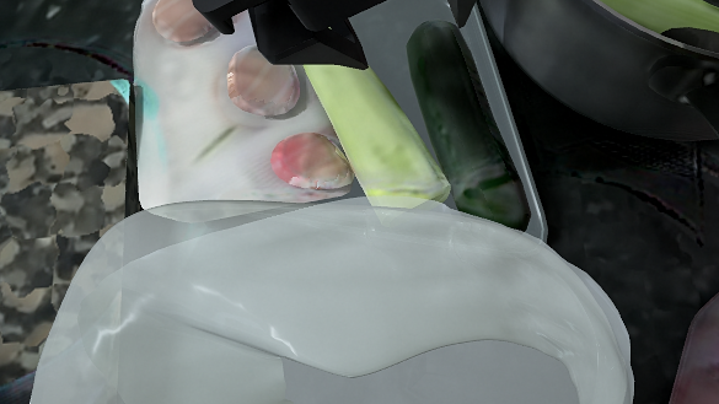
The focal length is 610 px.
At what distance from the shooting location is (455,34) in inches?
12.18

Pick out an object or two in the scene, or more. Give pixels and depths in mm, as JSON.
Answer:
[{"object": "dark green whole cucumber", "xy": [451, 89], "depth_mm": 297}, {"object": "pinkish-brown disc", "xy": [268, 82], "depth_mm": 319}]

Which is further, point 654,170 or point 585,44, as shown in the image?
point 654,170

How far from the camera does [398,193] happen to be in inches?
11.42

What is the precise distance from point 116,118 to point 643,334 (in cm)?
28.1

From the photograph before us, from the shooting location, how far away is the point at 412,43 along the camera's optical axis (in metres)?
0.31

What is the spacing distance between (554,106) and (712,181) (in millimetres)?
89

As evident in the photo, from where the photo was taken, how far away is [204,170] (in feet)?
1.00

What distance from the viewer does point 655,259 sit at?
0.30 metres

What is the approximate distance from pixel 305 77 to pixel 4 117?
6.03 inches

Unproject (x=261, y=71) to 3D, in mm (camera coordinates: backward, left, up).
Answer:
(-321, 51, 68)

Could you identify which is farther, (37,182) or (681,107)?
(37,182)

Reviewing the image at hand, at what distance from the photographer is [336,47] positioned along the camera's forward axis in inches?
8.85

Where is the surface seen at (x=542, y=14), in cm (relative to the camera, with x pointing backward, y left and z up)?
(-28.1, -8.4, 8.7)

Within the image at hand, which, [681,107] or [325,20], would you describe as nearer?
[325,20]

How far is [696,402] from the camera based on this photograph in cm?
27.4

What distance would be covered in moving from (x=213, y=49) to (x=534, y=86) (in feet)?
0.57

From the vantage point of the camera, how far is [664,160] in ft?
1.05
